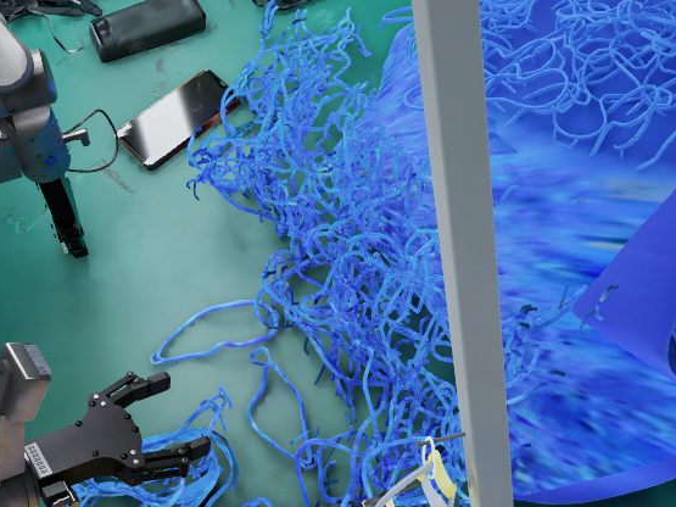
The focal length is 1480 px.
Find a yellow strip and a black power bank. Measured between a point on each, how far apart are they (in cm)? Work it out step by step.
Yellow strip: pixel (450, 490), depth ≈ 114.8 cm
Black power bank: pixel (152, 24), depth ≈ 197.9 cm
Offset in the image plane ≈ 57.9 cm
Depth offset = 197.9 - 114.8 = 83.1 cm
Distance = √(offset in the image plane² + depth offset²) = √(57.9² + 83.1²) = 101.3 cm
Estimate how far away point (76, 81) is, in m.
1.969
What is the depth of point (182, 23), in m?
1.978
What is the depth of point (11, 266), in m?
1.783
